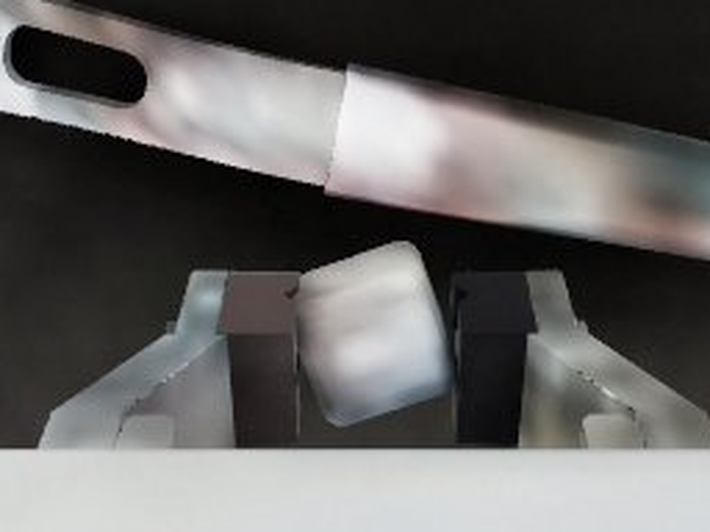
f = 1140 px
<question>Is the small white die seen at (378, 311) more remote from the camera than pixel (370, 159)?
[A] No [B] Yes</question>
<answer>A</answer>
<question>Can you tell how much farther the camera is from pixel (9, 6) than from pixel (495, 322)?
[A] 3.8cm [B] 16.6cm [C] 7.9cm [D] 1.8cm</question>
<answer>A</answer>
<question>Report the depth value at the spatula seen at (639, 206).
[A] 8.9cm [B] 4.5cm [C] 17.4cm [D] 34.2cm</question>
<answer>C</answer>
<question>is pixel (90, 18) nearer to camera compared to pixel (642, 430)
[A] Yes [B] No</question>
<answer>B</answer>
